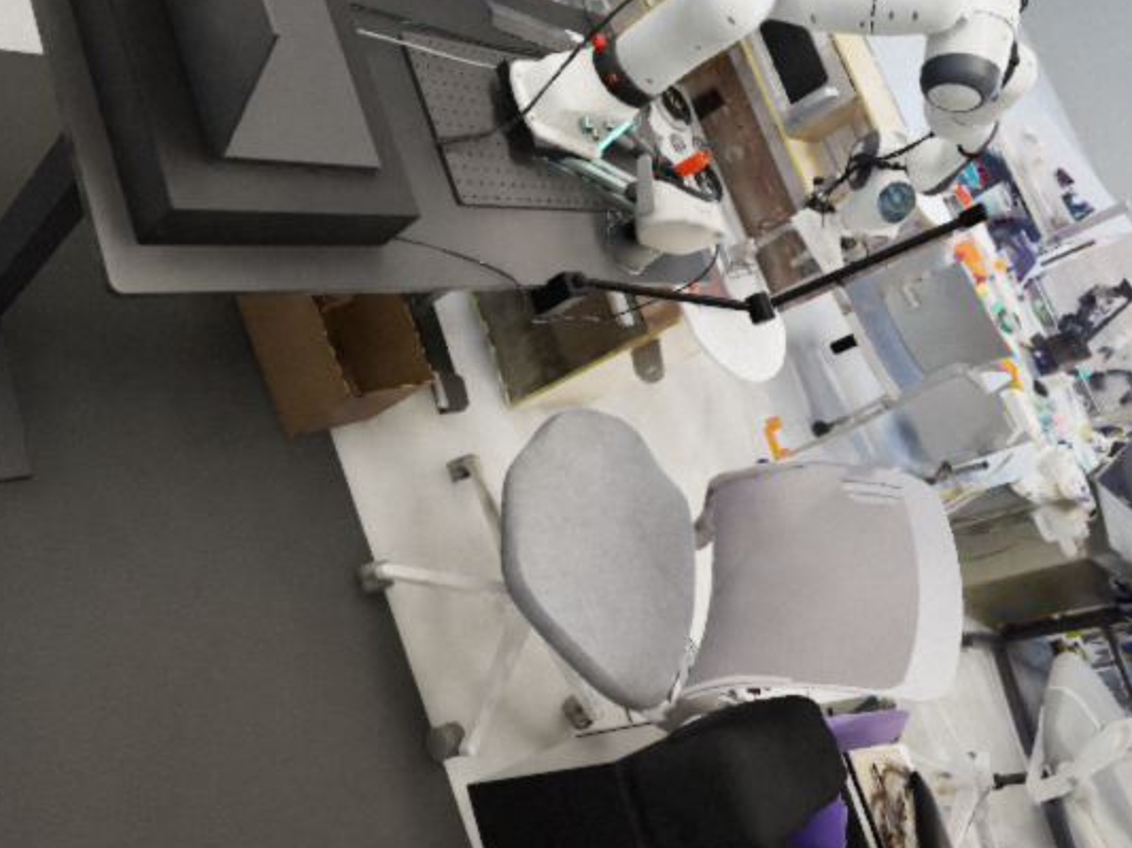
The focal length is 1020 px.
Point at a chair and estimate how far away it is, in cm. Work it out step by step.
Location: (886, 581)
Edges: (448, 591), (951, 531)
Size in pixels = sqrt((951 - 448)**2 + (591 - 531)**2) = 507 px
True size ~ 91.3 cm
Depth = focal length * true size / size in pixels = 1020 * 91.3 / 507 = 183.7 cm
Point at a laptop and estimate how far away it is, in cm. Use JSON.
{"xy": [255, 9], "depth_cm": 97.8}
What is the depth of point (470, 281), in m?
1.499
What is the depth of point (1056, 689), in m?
2.713
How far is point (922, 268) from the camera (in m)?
2.668
